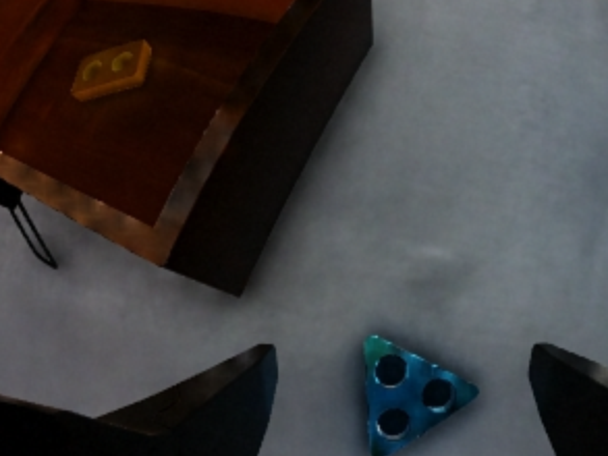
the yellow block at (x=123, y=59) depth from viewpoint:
207 mm.
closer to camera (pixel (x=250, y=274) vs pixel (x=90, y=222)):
Pixel (x=90, y=222).
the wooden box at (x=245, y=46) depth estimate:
199 mm.
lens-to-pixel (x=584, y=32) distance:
182 mm.
